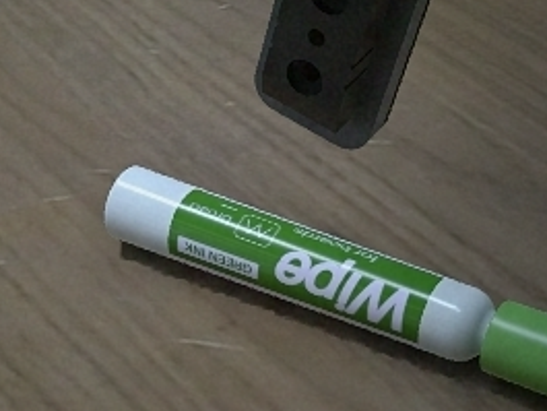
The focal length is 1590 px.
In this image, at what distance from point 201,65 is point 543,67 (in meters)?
0.10

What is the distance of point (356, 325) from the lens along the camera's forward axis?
13.91 inches

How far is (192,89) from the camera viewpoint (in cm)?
44.0

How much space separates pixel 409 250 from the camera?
14.97 inches

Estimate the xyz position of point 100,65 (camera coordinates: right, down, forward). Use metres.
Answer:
(-0.049, -0.040, 0.451)

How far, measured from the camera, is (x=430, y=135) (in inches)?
16.51

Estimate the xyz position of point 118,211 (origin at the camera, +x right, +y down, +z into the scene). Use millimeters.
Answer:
(-36, 1, 372)

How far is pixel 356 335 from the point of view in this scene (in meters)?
0.36

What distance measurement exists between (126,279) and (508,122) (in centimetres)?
11.5

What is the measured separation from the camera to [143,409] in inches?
13.29

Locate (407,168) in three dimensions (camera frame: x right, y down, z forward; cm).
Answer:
(3.4, -0.9, 40.8)

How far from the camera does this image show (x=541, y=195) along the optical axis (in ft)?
1.30

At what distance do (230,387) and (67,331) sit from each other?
42 millimetres

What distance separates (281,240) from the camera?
0.36 meters

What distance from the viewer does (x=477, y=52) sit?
452mm
